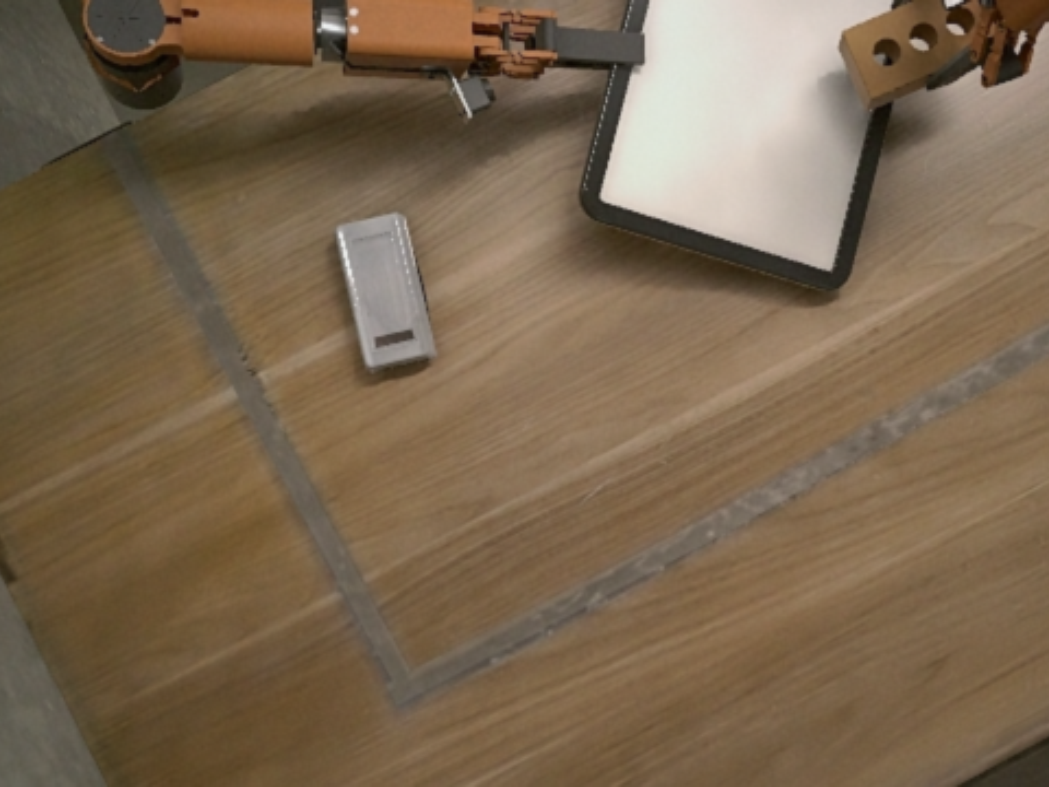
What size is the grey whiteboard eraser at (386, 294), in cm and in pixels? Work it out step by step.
Real span ~ 11.1 cm
Edges: (369, 219), (403, 365)
Span in pixels = sqrt((403 - 369)**2 + (365 - 219)**2) = 150 px
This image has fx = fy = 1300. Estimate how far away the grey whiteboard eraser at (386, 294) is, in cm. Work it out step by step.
Distance from the camera = focal length * real span / span in pixels = 1300 * 11.1 / 150 = 96.2 cm
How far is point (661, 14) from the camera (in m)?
0.934
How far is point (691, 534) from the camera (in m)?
0.991
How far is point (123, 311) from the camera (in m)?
0.987
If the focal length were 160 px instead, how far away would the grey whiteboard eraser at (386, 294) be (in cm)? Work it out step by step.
Distance from the camera = focal length * real span / span in pixels = 160 * 11.1 / 150 = 11.8 cm
